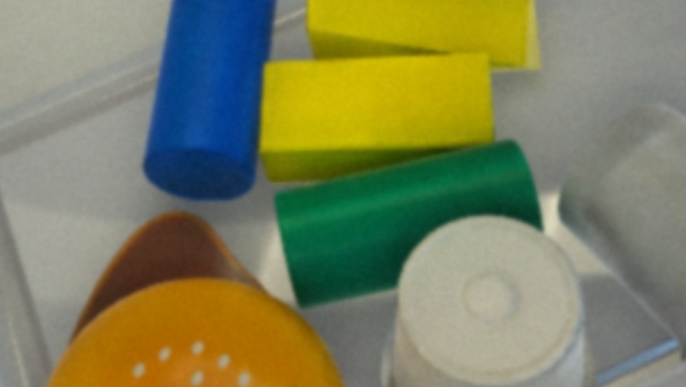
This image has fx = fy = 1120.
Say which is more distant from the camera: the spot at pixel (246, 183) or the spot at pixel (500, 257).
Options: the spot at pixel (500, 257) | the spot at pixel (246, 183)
the spot at pixel (246, 183)
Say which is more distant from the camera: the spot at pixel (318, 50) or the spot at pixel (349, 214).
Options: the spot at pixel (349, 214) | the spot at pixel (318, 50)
the spot at pixel (318, 50)
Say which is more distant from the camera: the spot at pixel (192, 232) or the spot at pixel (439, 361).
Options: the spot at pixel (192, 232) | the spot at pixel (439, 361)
the spot at pixel (192, 232)
